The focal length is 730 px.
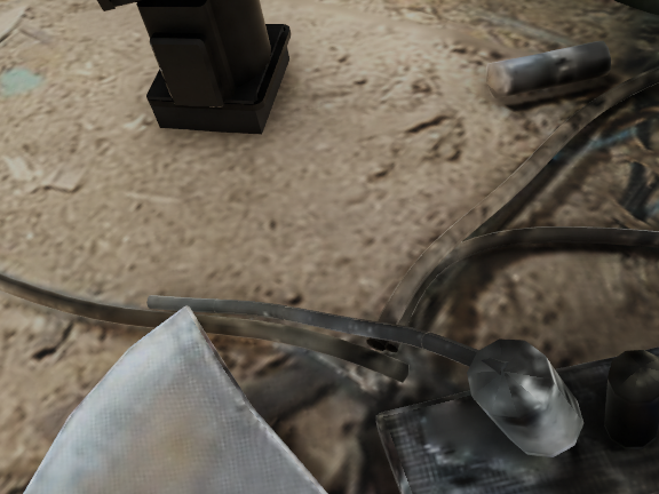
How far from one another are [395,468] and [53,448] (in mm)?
116

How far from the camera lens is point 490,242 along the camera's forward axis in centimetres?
31.1

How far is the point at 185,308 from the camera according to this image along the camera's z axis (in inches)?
10.63

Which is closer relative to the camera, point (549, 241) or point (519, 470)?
point (519, 470)

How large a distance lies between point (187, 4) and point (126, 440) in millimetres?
194

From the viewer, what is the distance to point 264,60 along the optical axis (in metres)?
0.38

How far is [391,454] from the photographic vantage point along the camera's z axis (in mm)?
244

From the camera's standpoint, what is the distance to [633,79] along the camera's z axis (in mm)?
363

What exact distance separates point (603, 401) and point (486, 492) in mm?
50

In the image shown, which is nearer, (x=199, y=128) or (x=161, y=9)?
(x=161, y=9)

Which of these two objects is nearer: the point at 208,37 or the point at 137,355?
the point at 137,355

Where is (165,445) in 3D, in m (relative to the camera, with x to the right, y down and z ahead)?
(-0.054, 0.066, 0.241)

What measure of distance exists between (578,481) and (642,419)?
2.8 cm

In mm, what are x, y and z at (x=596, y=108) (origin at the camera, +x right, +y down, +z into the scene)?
(127, -66, 352)

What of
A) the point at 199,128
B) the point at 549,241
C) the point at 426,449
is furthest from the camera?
the point at 199,128

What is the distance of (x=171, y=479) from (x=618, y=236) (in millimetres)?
202

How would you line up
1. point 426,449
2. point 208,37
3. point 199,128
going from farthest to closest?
point 199,128, point 208,37, point 426,449

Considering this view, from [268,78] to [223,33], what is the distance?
3.8 cm

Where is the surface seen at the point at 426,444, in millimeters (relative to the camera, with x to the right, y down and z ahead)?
(32, 65, 243)

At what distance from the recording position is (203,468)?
0.769ft

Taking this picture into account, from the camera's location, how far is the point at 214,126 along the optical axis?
38.5cm

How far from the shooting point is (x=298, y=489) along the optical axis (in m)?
0.23

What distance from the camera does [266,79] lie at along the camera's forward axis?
376 millimetres
